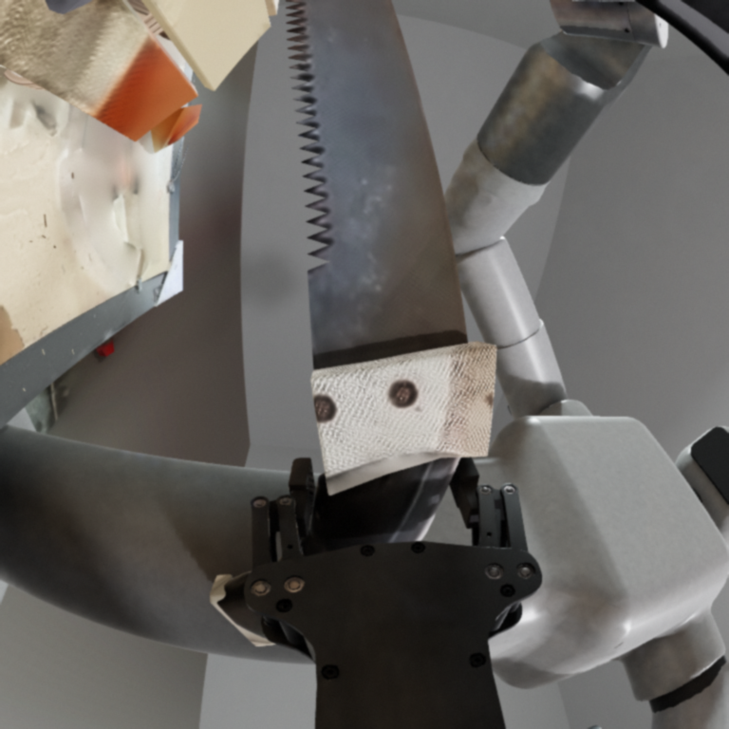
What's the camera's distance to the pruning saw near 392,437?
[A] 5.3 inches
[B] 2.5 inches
A
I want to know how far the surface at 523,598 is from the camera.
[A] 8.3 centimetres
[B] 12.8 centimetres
A
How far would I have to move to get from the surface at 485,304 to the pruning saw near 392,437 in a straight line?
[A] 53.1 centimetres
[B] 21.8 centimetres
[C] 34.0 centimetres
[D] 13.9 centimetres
C
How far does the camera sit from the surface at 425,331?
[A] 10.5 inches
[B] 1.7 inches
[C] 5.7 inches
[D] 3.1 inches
C
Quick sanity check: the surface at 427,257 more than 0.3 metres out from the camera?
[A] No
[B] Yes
A
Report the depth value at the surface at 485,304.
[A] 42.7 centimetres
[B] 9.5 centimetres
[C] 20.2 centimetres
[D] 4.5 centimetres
A
